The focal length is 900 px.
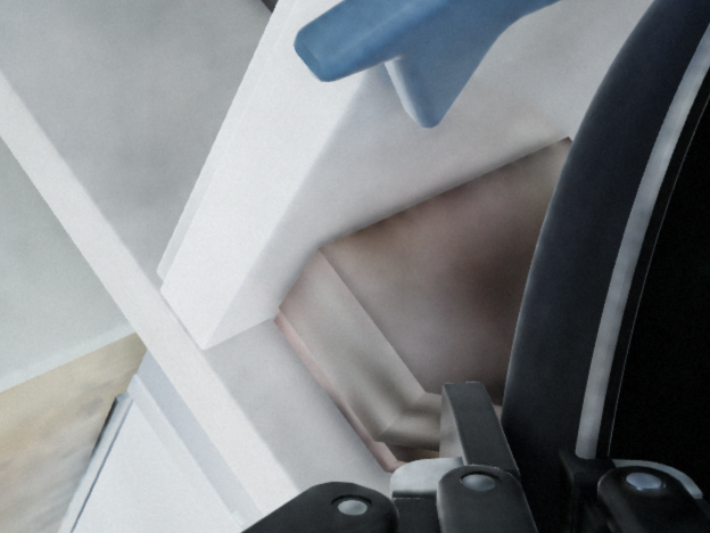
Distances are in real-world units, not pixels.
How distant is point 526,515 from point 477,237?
0.127 metres

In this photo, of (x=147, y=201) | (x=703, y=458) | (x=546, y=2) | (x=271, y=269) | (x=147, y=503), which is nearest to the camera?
(x=546, y=2)

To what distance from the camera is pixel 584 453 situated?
136 millimetres

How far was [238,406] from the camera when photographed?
8.54 inches

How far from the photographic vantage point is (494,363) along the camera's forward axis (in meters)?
0.212

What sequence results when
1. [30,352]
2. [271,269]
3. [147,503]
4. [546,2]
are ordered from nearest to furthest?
[546,2] < [271,269] < [30,352] < [147,503]

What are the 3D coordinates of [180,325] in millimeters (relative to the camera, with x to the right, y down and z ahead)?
(-44, 15, 223)

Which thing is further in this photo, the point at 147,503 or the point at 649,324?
the point at 147,503

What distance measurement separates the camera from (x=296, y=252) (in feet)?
0.672

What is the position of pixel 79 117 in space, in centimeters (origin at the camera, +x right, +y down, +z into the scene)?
(-7.7, -4.1, 24.7)

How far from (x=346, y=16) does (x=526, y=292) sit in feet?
0.202

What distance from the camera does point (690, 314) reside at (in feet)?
0.630

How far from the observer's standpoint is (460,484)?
122mm

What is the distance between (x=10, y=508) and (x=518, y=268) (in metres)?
1.715

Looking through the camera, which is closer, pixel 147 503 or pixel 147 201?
pixel 147 201

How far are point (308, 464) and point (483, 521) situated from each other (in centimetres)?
10.8

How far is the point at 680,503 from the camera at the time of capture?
118 millimetres

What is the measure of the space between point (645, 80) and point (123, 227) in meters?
0.138

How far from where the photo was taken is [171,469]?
157.8cm

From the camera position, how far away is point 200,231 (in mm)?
203

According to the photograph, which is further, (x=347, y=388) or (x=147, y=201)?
(x=147, y=201)

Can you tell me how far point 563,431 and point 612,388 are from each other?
0.034 feet

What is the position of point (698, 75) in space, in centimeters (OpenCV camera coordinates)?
(5.4, -3.0, 14.2)
